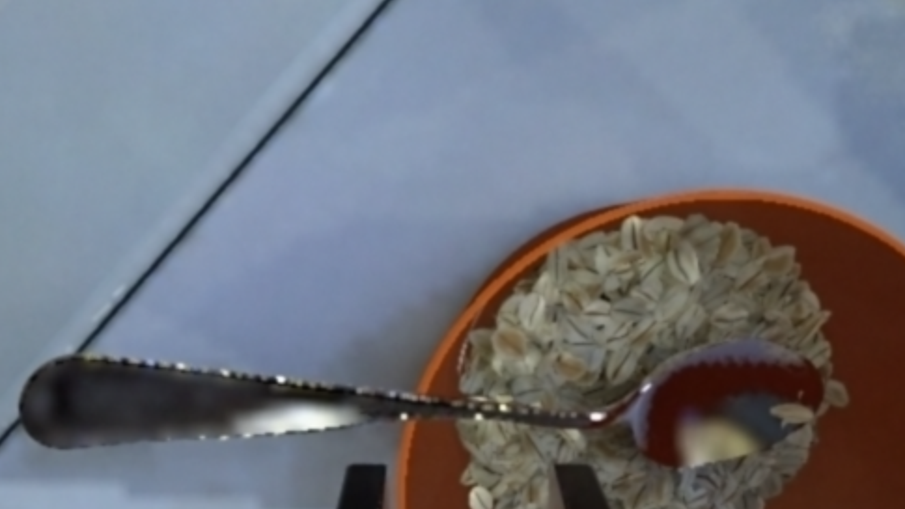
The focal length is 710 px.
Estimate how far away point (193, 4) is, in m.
0.16
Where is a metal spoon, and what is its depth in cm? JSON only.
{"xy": [79, 405], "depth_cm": 10.4}
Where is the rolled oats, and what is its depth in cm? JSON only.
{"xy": [540, 310], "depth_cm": 15.5}
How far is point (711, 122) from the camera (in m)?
0.17
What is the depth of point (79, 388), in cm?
10.3
